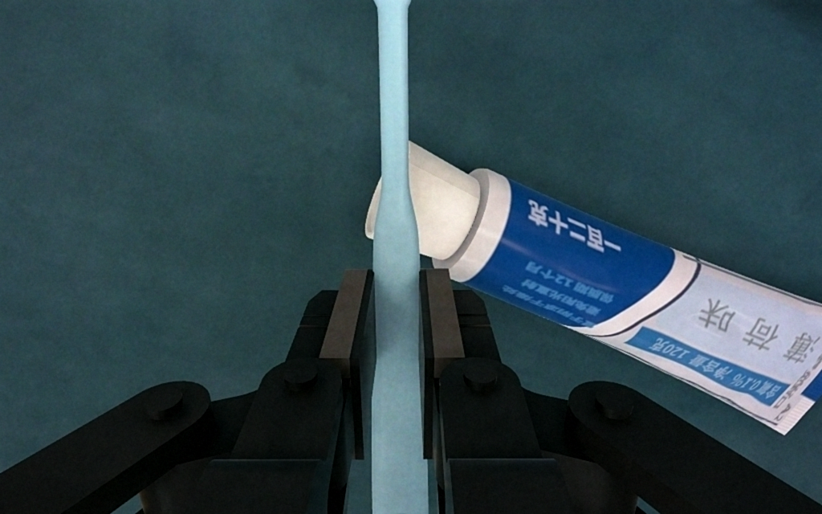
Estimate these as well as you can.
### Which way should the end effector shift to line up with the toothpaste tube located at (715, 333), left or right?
My answer: right.

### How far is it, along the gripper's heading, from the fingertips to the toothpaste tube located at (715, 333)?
5.2 cm forward.

